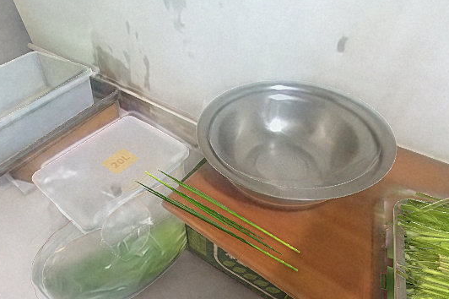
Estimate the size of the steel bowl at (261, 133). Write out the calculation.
Physical span ≈ 33.2 cm
Opposite edges: (197, 143), (396, 143)
Span in the image = 396 - 197 = 199 px
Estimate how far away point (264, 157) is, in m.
0.604
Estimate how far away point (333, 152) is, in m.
0.592
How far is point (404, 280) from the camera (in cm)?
37.2
